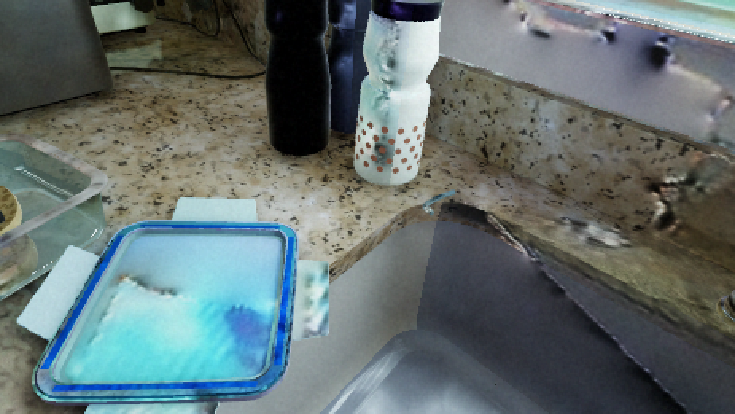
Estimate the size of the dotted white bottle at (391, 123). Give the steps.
Physical size ≈ 18.6 cm
Edge pixels: (384, 184), (404, 20)
Size in pixels = √((404 - 384)² + (184 - 20)²) = 165 px
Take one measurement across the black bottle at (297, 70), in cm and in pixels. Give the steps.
Physical size ≈ 7.5 cm
Edge pixels: (266, 70), (329, 70)
Size in pixels = 329 - 266 = 63 px
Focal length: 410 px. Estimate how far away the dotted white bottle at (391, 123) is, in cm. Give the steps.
Depth = focal length × physical size / size in pixels = 410 × 18.6 / 165 = 46.2 cm
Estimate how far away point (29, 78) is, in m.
0.55
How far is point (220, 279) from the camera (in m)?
0.37
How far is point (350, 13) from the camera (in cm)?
50.0
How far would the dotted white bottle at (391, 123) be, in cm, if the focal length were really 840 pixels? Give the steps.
Depth = focal length × physical size / size in pixels = 840 × 18.6 / 165 = 94.7 cm
